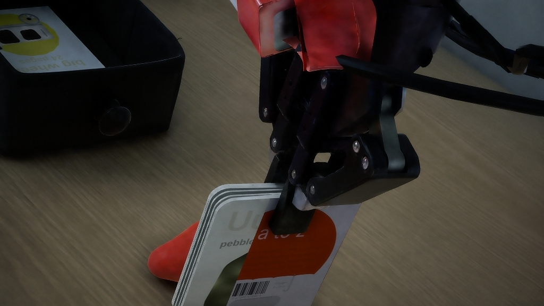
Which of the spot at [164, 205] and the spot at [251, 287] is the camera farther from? Between the spot at [251, 287] and the spot at [164, 205], the one that lies farther from the camera is the spot at [164, 205].
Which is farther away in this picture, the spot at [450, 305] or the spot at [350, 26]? Of the pair the spot at [450, 305] and the spot at [350, 26], the one farther out is the spot at [450, 305].
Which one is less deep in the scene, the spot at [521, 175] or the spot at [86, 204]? Comparing the spot at [521, 175] and the spot at [86, 204], the smaller distance from the camera belongs to the spot at [86, 204].
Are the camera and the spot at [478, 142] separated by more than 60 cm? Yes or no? yes
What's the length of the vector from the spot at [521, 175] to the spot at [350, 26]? The straight-line distance between the spot at [521, 175] and the spot at [350, 26] is 53.1 cm.
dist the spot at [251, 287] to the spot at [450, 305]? The distance separating the spot at [251, 287] and the spot at [450, 305] is roughly 17.0 cm.
